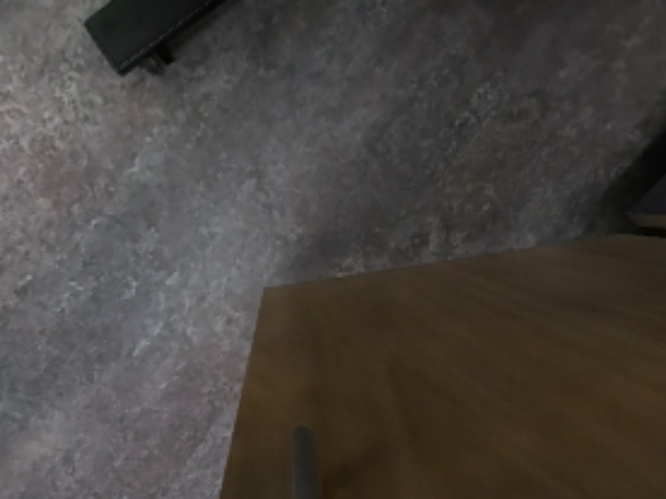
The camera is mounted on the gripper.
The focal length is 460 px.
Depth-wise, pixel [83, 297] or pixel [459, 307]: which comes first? pixel [459, 307]
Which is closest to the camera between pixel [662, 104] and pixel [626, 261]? pixel [626, 261]
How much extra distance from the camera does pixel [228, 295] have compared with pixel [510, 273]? 192 millimetres
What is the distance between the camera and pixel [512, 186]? 715 millimetres
